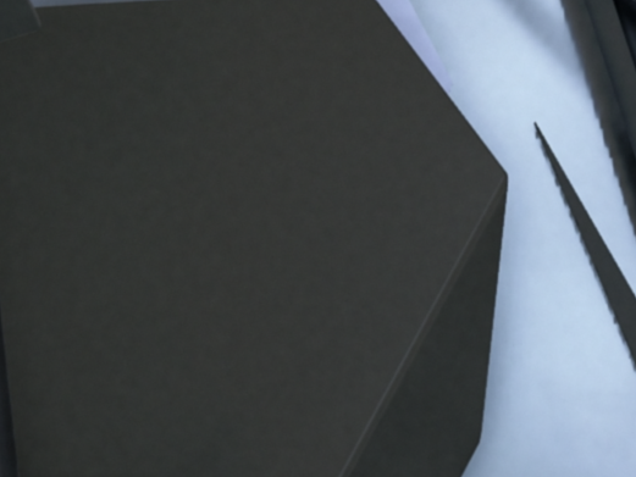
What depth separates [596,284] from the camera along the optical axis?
1.820 feet

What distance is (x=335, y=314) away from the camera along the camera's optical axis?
1.689ft

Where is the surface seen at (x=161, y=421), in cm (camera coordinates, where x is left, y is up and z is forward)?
(3.9, -4.6, 50.6)

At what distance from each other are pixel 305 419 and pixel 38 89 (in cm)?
11.8

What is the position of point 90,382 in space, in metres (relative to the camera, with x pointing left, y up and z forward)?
(0.058, -0.037, 0.510)

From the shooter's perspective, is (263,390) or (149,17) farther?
(149,17)

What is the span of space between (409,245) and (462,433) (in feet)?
0.176

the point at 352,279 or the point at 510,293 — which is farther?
the point at 510,293

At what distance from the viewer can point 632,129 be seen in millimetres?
558

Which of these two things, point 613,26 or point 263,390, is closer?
point 263,390

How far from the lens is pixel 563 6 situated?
575mm

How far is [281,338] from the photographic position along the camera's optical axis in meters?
0.513

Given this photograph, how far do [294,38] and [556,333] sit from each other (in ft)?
0.353

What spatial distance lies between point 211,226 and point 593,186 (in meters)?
0.111

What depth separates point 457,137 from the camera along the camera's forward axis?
1.744 ft

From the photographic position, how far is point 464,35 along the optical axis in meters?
0.572

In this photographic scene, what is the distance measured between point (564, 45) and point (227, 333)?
0.135m

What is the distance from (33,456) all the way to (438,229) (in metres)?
0.119

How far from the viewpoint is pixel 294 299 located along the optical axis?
51.6 cm

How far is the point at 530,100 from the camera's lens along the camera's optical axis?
1.863 feet

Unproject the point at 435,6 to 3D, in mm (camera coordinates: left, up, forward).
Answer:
(-33, 66, 574)
